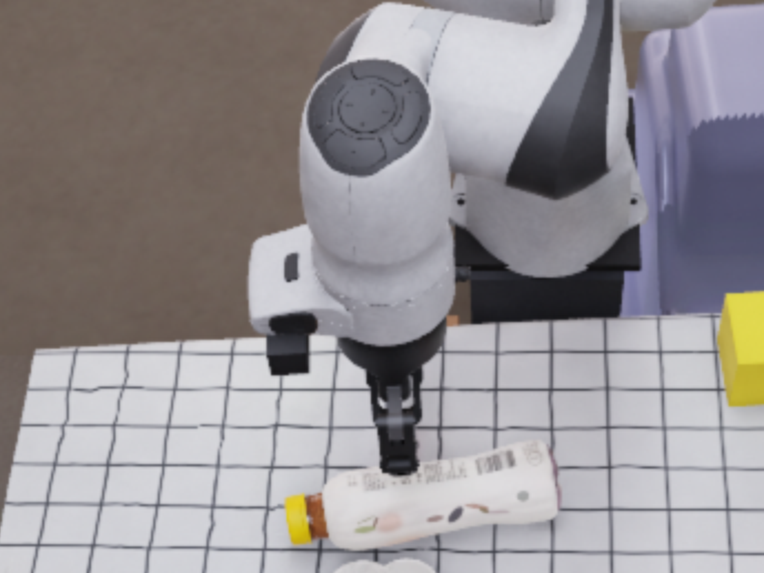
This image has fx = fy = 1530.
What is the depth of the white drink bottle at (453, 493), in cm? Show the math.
Real size ≈ 20.3 cm
Opposite edges: (306, 517), (557, 477)
Size in the image = √((557 − 306)² + (517 − 477)²) = 254 px
Depth = focal length × real size ÷ size in the image = 1530 × 20.3 ÷ 254 = 122.3 cm
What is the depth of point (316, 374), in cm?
135.5
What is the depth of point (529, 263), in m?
1.382
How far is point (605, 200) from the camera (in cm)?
134.9
